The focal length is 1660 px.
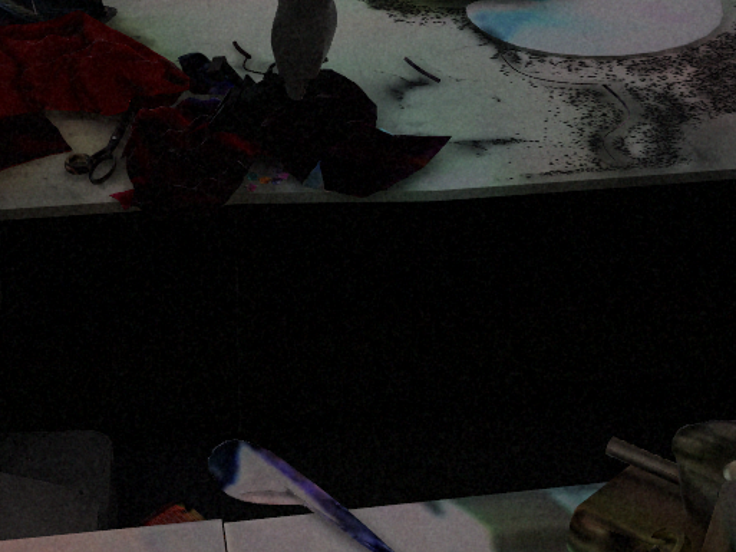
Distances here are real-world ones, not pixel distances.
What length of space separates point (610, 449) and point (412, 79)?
1.071 m

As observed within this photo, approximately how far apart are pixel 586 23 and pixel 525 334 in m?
0.729

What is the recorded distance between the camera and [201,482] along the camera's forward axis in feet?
11.956

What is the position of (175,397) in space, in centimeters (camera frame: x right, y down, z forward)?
(-41.3, 26.2, 357.5)

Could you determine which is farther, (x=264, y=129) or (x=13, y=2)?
(x=13, y=2)

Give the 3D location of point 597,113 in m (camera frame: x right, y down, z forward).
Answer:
(0.454, -0.320, 3.259)

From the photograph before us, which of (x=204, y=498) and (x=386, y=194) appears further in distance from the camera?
(x=204, y=498)

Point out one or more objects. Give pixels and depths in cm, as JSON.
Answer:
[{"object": "dark scissors", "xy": [76, 158], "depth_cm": 305.9}]

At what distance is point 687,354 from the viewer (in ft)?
12.263

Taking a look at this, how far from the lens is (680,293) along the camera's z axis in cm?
390.9

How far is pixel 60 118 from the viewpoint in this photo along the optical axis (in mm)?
3181

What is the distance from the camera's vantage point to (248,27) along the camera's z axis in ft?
11.379

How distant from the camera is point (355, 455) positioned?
372.4cm

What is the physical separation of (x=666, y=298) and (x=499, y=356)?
46.2 centimetres

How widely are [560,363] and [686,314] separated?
361mm

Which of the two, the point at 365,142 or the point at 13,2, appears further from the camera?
the point at 13,2

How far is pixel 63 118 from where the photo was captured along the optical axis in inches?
125.25

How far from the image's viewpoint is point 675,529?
7.907 feet
